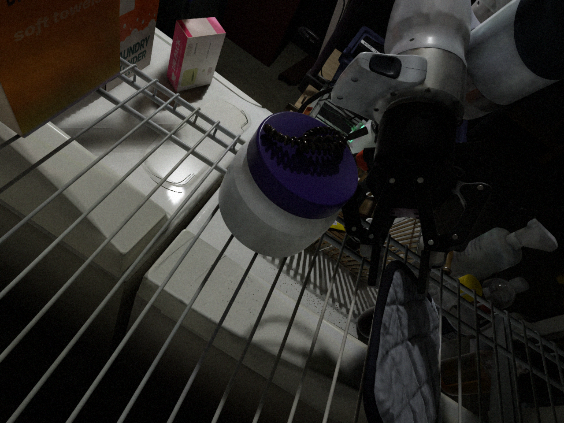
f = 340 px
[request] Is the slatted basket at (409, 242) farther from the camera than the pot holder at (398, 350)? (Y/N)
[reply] Y
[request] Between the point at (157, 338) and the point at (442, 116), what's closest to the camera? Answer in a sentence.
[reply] It looks like the point at (442, 116) is nearer.
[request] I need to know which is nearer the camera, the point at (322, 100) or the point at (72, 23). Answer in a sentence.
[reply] The point at (72, 23) is the nearer one.
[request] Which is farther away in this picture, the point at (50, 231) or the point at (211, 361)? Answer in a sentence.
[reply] It's the point at (211, 361).
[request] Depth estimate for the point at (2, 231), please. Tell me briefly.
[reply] Maybe 643 millimetres.
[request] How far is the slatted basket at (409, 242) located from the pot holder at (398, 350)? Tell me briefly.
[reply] Close to 532 millimetres.
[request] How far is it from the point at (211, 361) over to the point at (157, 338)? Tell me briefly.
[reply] Estimated: 129 millimetres.
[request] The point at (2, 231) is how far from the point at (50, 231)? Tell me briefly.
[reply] Estimated: 216 millimetres.
